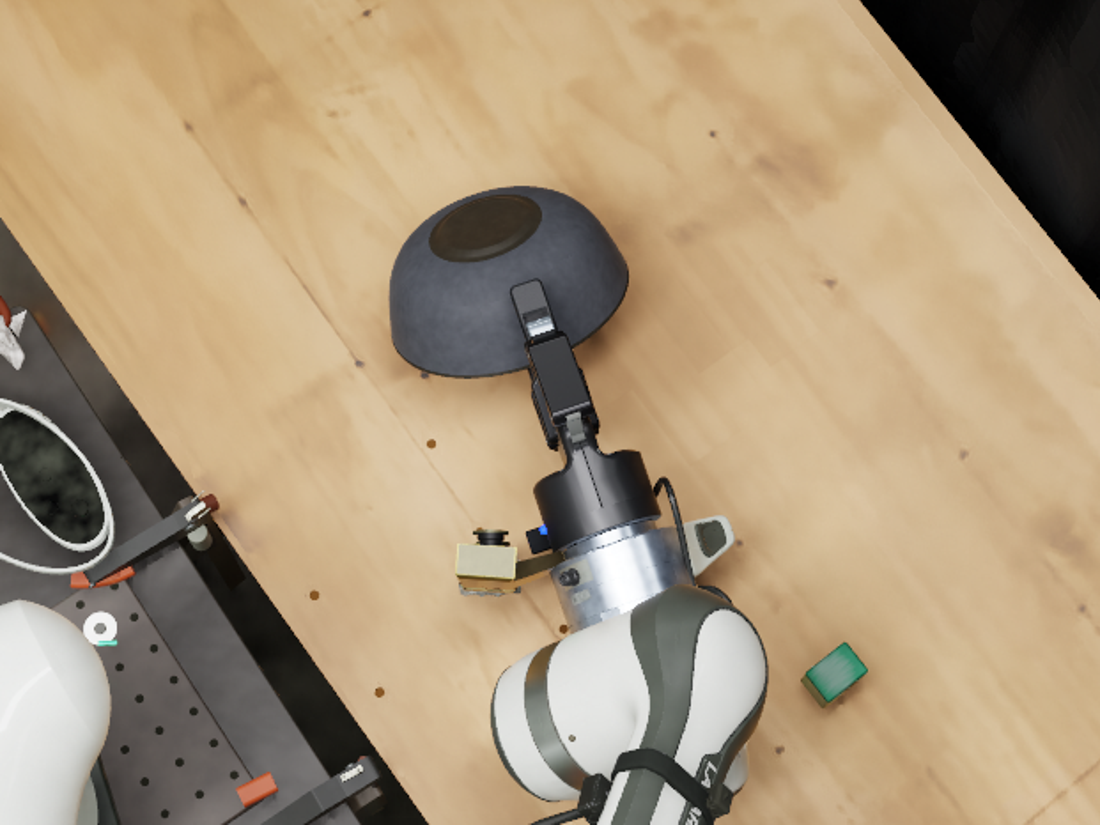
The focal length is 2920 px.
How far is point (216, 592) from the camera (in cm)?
275.4
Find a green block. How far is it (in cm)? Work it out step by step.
Position in the image: (835, 677)
Edges: (810, 693), (857, 656)
Span in the image = √((857 − 810)² + (693 − 656)²) = 60 px
True span ≈ 4.2 cm
Distance from the camera = focal length × true span ÷ span in the image = 2920 × 4.2 ÷ 60 = 204.4 cm
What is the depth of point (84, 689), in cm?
156.9
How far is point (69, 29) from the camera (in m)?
2.125
